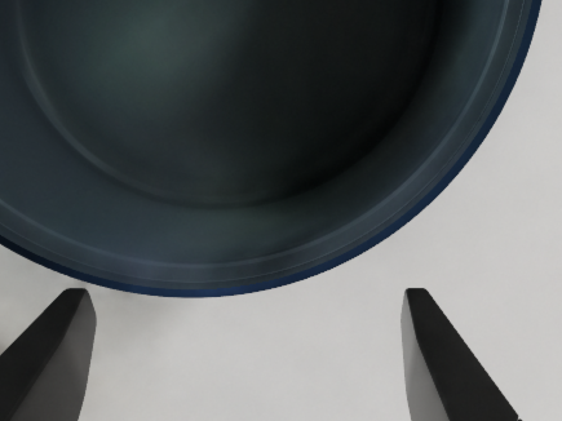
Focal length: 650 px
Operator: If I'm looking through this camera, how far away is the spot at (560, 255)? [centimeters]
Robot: It's about 25.2 centimeters away.
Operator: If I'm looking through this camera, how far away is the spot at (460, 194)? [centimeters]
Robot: It's about 24.9 centimeters away.
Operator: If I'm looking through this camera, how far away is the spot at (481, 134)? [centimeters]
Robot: It's about 15.9 centimeters away.
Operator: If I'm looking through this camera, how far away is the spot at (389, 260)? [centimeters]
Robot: It's about 25.5 centimeters away.
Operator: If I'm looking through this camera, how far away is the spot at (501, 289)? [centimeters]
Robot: It's about 25.6 centimeters away.
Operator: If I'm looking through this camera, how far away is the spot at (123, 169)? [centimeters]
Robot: It's about 24.7 centimeters away.
